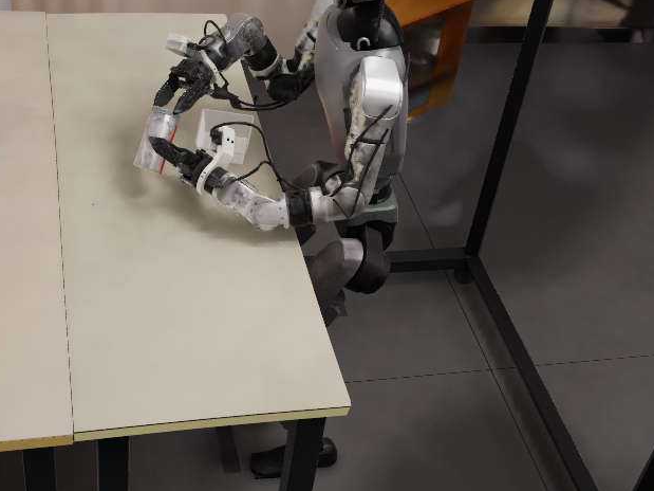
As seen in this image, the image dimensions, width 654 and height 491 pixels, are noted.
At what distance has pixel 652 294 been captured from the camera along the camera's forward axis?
3055mm

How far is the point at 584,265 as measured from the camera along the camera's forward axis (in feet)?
10.239

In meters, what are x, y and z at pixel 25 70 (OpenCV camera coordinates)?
(-0.608, -0.353, 2.111)

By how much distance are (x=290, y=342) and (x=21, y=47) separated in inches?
38.61

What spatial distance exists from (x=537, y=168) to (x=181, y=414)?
88.72 inches

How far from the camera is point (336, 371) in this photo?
5.195 feet

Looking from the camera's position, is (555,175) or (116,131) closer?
(116,131)

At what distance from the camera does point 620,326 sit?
9.610 ft

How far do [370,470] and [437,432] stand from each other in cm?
21.6

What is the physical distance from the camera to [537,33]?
2.457m

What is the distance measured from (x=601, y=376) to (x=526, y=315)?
0.886 feet

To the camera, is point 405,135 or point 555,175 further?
point 555,175

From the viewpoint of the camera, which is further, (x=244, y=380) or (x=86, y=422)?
(x=244, y=380)

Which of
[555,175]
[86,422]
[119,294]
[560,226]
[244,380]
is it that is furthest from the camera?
[555,175]

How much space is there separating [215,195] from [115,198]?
0.200 m

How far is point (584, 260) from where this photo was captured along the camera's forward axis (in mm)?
3136

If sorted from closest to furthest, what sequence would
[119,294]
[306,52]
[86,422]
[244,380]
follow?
[86,422] < [244,380] < [119,294] < [306,52]

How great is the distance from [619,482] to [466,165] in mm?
1281

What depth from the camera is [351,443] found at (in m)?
2.481

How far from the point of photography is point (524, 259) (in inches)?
122.17

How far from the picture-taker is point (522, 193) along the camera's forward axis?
3365mm

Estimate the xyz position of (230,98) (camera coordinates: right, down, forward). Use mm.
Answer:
(-179, -272, 1941)

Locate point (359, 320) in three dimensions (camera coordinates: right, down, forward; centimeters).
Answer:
(8.8, 20.1, 281.2)
